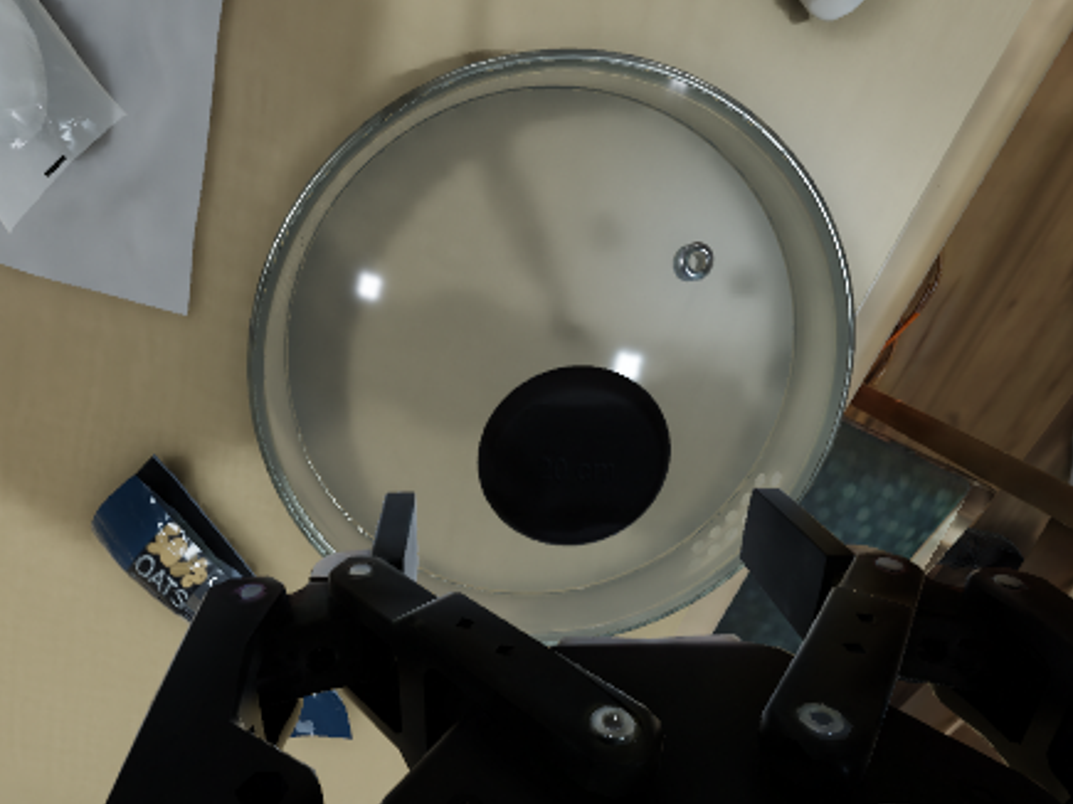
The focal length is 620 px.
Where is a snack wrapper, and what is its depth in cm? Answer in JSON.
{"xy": [183, 566], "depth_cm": 25.5}
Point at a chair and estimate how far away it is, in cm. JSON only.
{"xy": [896, 492], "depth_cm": 61.5}
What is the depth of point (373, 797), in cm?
34.5
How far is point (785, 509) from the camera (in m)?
0.145
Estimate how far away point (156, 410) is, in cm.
24.2
